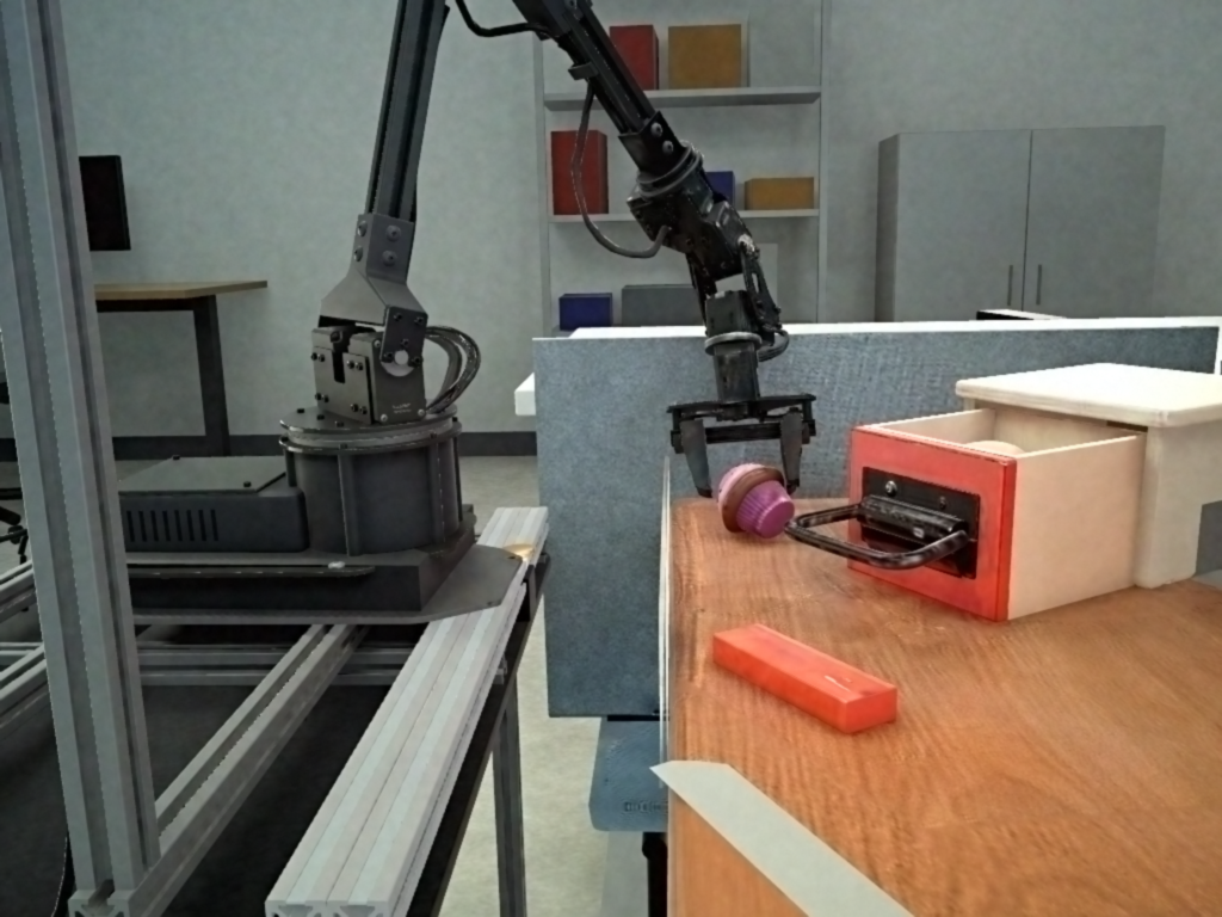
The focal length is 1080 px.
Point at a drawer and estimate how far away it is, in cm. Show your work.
Position in the image: (1001, 543)
Opposite edges: (849, 490), (1137, 538)
Size in pixels = √((1137 - 849)² + (538 - 490)²) = 292 px
Real size ≈ 15.8 cm
Distance = focal length · real size / size in pixels = 1080 · 15.8 / 292 = 58.4 cm
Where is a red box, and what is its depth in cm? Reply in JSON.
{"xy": [822, 690], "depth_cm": 44.6}
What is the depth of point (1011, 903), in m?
0.327
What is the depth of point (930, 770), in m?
0.408
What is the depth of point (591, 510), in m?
0.856
